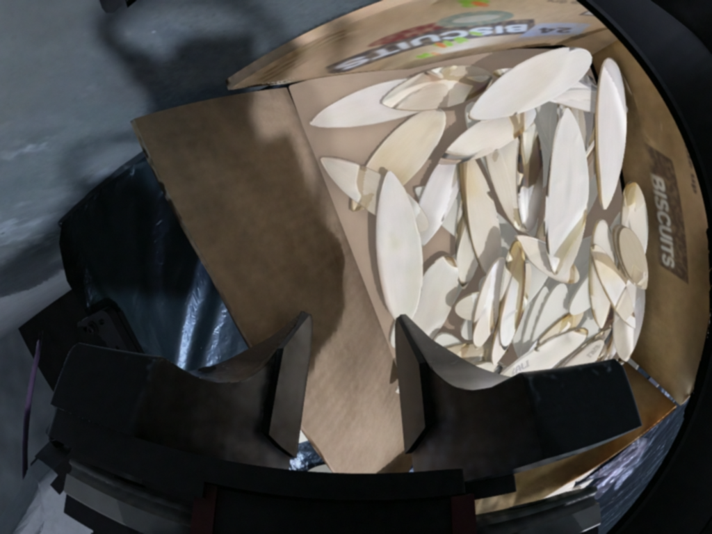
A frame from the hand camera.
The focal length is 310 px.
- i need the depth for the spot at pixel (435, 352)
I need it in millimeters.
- Roughly 94 millimeters.
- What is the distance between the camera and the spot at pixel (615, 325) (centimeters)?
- Looks like 20.4 centimeters.
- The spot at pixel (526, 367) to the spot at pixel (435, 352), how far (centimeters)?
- Straight line: 16.7 centimeters.
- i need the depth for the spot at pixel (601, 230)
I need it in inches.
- It's roughly 6.8 inches from the lens.
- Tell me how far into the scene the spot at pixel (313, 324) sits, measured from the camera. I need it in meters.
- That's 0.174 meters.
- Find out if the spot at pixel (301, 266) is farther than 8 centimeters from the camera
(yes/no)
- Yes.
